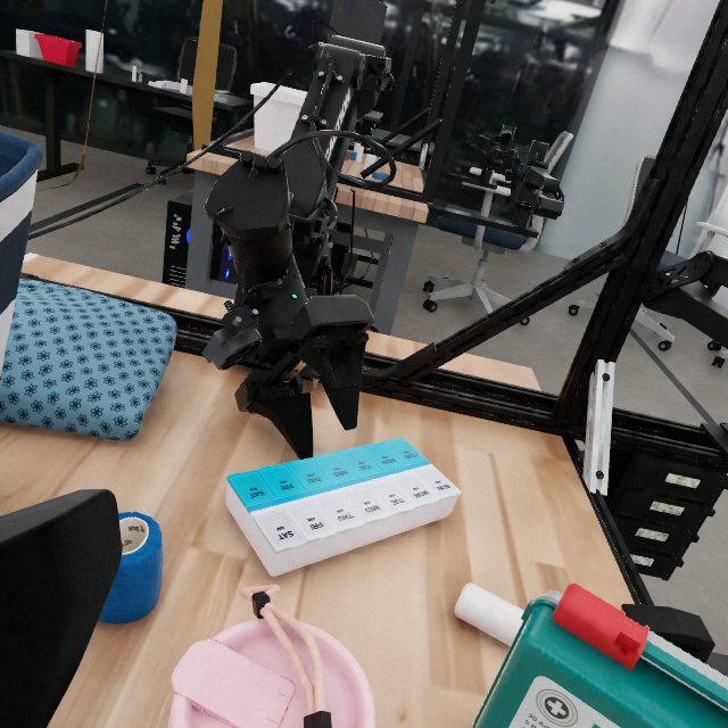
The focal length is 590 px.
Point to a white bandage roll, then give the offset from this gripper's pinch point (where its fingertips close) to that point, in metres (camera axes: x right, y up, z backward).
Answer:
(477, 610), offset (0.072, -0.155, -0.346)

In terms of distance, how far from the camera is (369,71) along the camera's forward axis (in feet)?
2.27

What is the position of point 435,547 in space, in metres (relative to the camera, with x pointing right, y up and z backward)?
(0.060, -0.156, -0.502)

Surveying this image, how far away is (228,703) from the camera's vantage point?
26.0 centimetres

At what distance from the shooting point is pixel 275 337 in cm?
51.4

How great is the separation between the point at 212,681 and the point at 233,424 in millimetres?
348

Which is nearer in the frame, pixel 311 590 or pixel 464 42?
pixel 311 590

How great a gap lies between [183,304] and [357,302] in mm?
422

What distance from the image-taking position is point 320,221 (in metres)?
0.56

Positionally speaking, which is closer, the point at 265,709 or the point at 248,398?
the point at 265,709

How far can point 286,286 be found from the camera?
53.9 cm

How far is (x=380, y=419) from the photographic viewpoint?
0.67m

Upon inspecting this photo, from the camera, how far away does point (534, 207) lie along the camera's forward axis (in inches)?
67.28

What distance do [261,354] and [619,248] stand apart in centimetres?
38.5

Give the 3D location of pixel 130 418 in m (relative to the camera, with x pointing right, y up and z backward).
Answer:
(-0.205, -0.047, -0.520)

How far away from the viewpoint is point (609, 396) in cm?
66.6

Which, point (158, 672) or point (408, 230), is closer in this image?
point (158, 672)

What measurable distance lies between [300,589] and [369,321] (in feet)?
0.70
